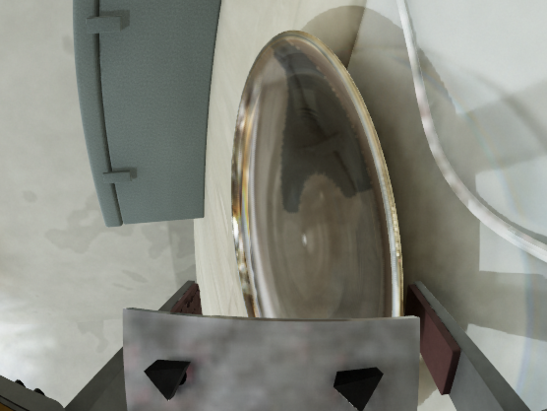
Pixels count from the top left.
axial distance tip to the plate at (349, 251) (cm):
6.3
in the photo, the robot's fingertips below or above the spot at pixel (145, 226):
below
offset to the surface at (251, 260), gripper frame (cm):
left 7.2, down 6.7, forward 24.1
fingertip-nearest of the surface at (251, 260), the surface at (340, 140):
surface at (340, 140)
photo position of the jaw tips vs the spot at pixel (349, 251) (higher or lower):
lower
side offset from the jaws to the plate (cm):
right 2.8
